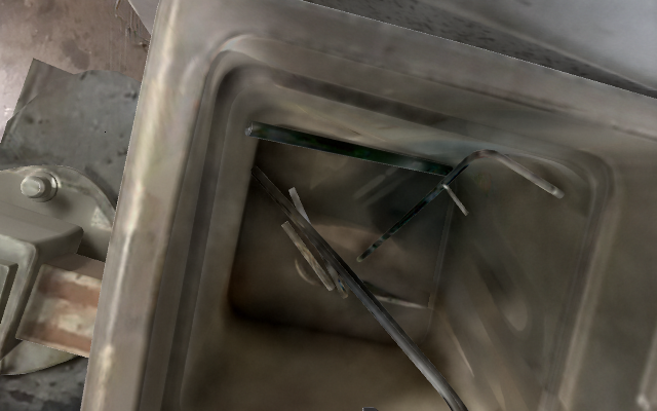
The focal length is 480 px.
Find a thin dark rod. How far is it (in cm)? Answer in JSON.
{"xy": [382, 239], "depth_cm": 27.1}
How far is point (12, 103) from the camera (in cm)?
131.5
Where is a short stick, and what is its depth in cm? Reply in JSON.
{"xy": [286, 225], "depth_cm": 28.8}
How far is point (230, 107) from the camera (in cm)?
17.0
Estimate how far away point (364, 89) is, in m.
0.168
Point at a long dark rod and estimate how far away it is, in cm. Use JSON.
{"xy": [293, 135], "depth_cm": 22.6}
